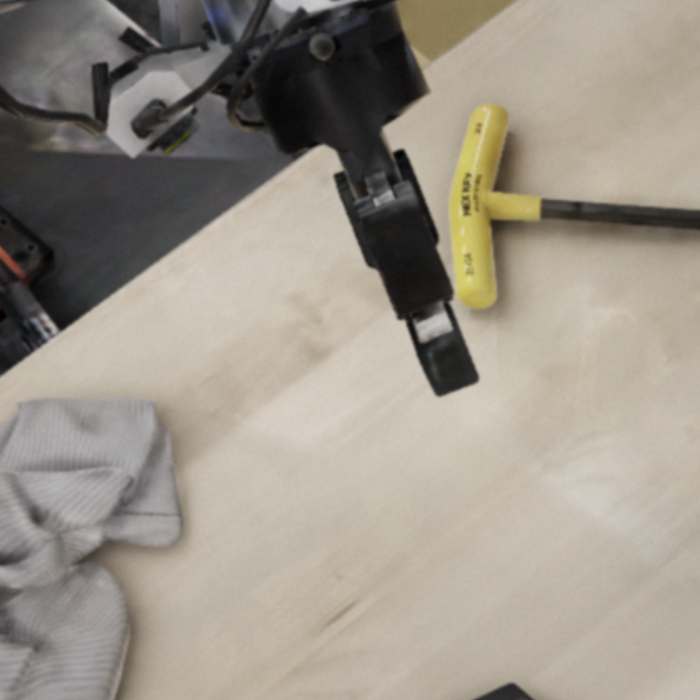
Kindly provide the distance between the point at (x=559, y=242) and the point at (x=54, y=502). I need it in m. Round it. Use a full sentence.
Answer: The vector from the point at (x=559, y=242) to the point at (x=54, y=502) has a length of 0.3 m.
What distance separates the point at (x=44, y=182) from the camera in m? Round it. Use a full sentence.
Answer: From the lens, the point at (x=44, y=182) is about 2.1 m away.
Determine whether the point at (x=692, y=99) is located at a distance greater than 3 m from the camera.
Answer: Nope.
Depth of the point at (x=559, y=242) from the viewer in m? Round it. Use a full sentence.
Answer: The camera is separated from the point at (x=559, y=242) by 1.9 m.
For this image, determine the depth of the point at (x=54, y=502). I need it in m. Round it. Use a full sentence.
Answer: In this image, the depth of the point at (x=54, y=502) is roughly 1.8 m.
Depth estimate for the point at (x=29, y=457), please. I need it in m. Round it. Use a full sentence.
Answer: The distance between the camera and the point at (x=29, y=457) comes out to 1.8 m.
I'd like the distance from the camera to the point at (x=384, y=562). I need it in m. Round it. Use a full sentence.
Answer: The distance between the camera and the point at (x=384, y=562) comes out to 1.8 m.
